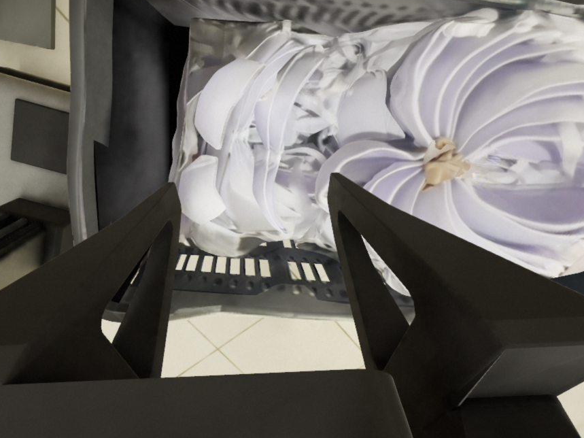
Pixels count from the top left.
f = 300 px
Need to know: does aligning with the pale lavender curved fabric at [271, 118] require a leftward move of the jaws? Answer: No.
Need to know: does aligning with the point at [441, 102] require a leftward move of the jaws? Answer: No.
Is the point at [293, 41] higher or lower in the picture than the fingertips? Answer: Higher.
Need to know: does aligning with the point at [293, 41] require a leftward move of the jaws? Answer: No.
